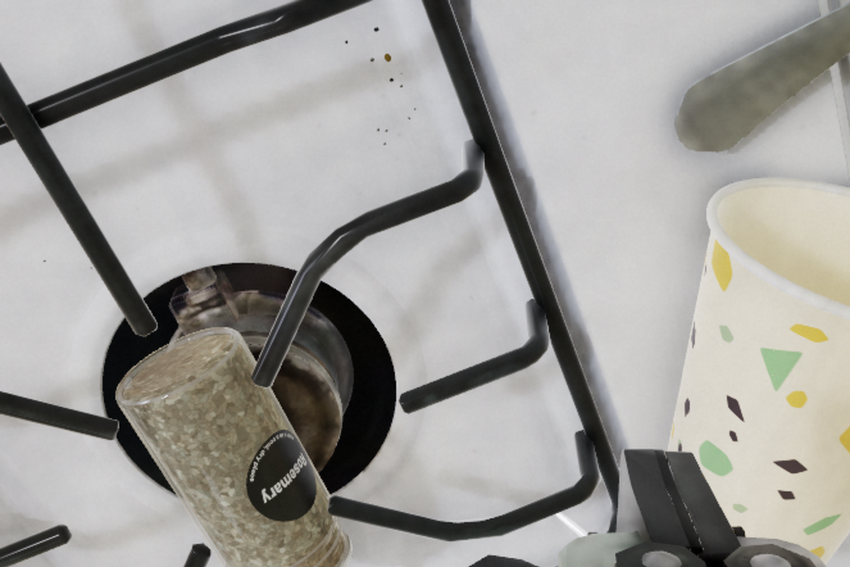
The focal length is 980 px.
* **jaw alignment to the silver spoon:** 4.0 cm right, 5.5 cm up
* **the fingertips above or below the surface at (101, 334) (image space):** below
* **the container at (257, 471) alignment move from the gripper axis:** 9.9 cm left, 4.9 cm down
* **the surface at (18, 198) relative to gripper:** 17.5 cm left, 2.9 cm up, 15.7 cm forward
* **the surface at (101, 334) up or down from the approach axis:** down
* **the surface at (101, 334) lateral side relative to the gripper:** left
